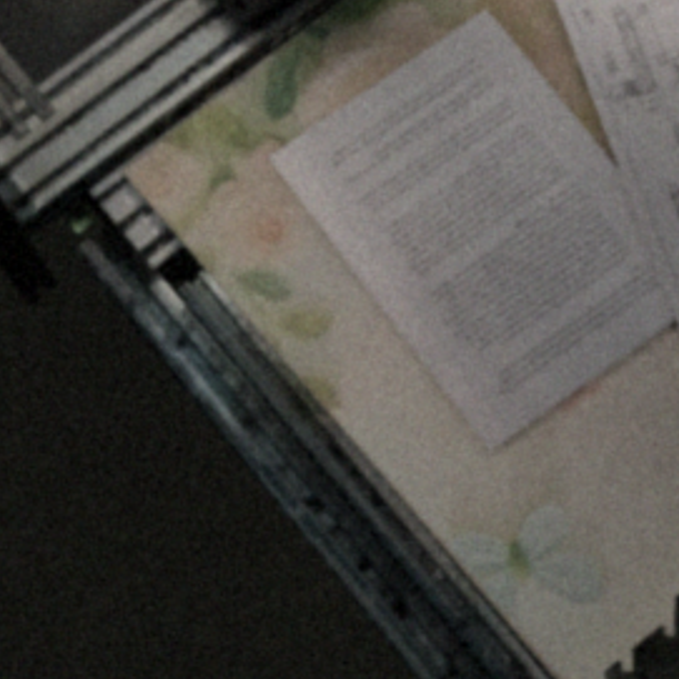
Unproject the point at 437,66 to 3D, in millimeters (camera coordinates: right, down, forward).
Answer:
(77, -214, 1937)

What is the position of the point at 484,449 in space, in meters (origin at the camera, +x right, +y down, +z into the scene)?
(0.108, 0.082, 1.834)

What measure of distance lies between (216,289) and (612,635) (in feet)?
1.331

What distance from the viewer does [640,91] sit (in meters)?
1.908

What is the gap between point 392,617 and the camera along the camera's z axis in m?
1.833

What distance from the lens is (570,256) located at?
1872mm

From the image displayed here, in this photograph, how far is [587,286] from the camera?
73.34 inches

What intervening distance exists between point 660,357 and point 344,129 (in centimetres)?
30.7

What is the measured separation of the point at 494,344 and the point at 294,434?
0.552 ft

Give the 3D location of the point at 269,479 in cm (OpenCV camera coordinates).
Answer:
(-5.3, 10.6, 187.9)

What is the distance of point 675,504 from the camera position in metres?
1.803

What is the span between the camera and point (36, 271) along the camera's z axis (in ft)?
8.824

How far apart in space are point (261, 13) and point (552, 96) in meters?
0.239

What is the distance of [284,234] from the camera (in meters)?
1.910

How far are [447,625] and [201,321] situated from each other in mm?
306

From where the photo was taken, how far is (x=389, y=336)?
1872 mm

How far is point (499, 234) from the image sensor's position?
188.5 cm
